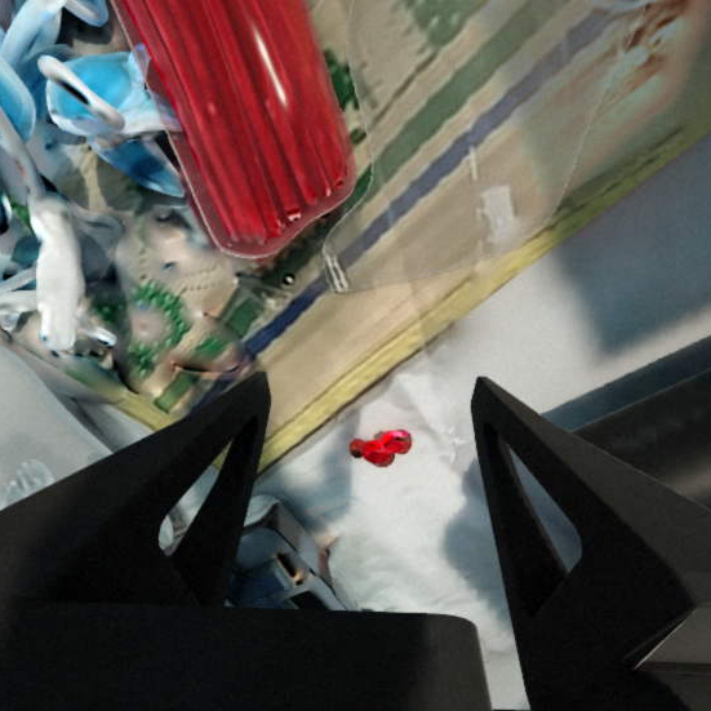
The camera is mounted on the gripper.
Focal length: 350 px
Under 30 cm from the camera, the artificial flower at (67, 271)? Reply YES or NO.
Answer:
YES
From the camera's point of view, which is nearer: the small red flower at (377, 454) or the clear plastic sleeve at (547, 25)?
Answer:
clear plastic sleeve
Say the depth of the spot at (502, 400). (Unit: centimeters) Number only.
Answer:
9.5
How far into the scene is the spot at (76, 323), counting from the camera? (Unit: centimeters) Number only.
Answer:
16.2
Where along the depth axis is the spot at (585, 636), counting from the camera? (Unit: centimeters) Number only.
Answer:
6.2
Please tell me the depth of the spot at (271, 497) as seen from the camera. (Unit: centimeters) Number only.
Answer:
30.8
